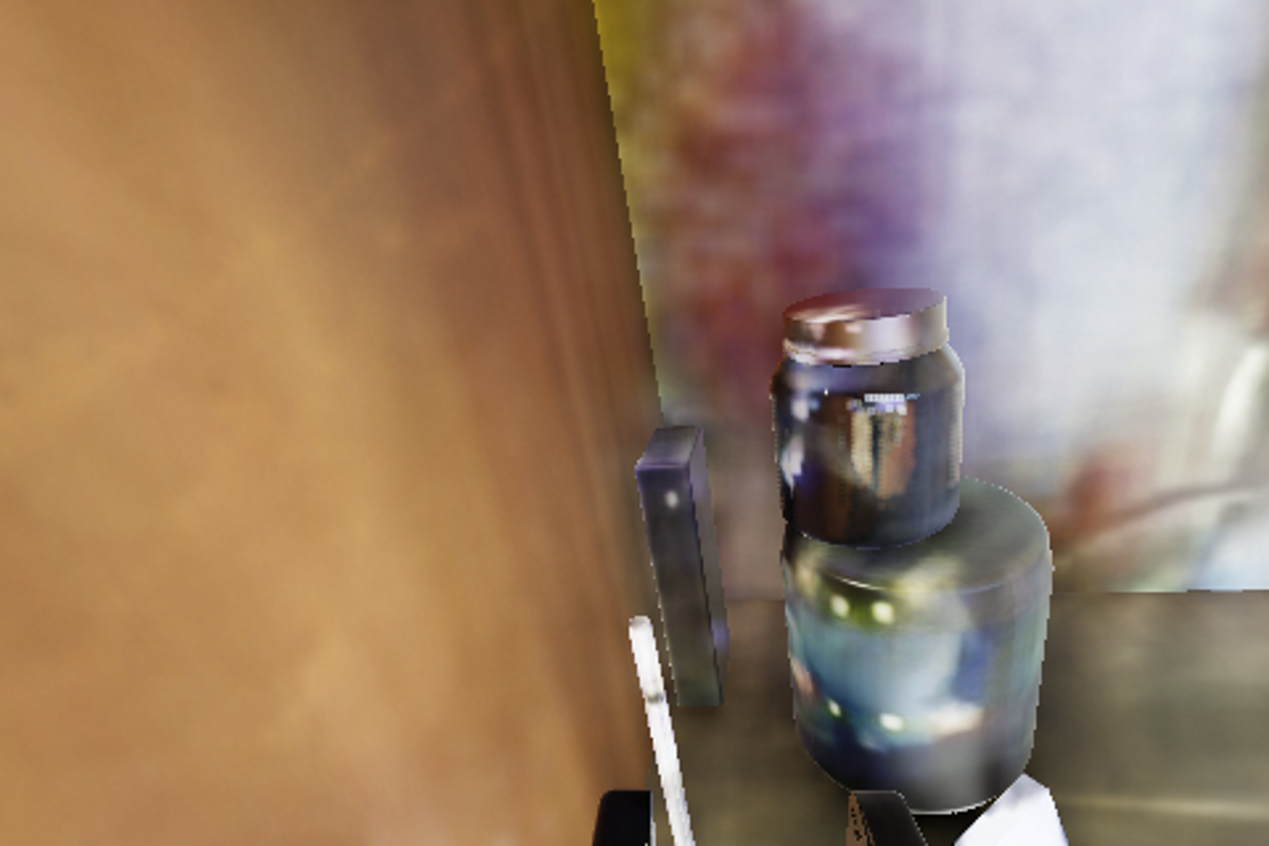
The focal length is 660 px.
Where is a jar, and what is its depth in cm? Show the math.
Location: (849, 458)
Endpoints: (867, 288), (867, 549)
Size in pixels = 549 - 288 = 261 px
Physical size ≈ 8.9 cm
Distance = focal length * physical size / size in pixels = 660 * 8.9 / 261 = 22.5 cm
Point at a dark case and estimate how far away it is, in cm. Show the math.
Location: (699, 633)
Endpoints: (665, 428), (702, 705)
Size in pixels = sqrt((702 - 665)^2 + (705 - 428)^2) = 279 px
Physical size ≈ 12.9 cm
Distance = focal length * physical size / size in pixels = 660 * 12.9 / 279 = 30.5 cm
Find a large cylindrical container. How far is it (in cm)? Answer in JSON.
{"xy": [929, 625], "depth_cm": 20.5}
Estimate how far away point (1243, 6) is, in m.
0.234
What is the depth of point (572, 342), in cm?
22.0
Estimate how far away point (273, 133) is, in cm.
10.2
